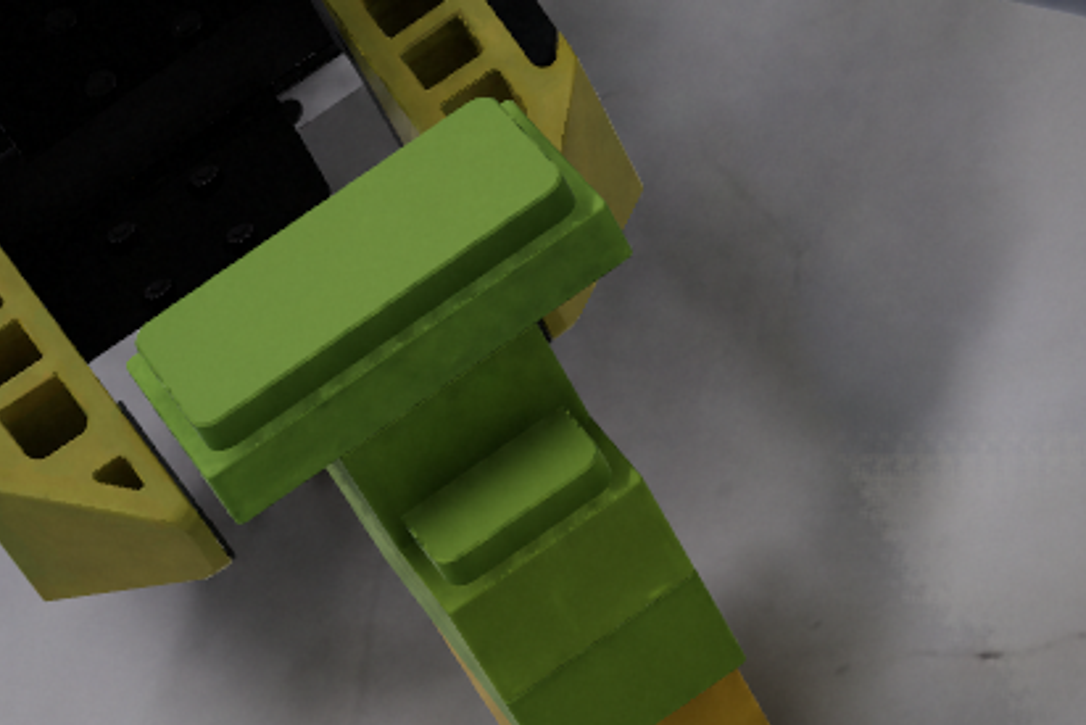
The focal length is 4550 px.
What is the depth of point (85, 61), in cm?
69.1
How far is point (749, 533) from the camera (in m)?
0.705
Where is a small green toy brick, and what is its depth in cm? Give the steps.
Location: (459, 444)
Opposite edges: (366, 506), (563, 370)
Size in pixels = sqrt((563 - 366)**2 + (506 - 370)**2) = 239 px
Real size ~ 3.2 cm
Depth = focal length * real size / size in pixels = 4550 * 3.2 / 239 = 60.9 cm
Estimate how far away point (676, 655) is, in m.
0.625
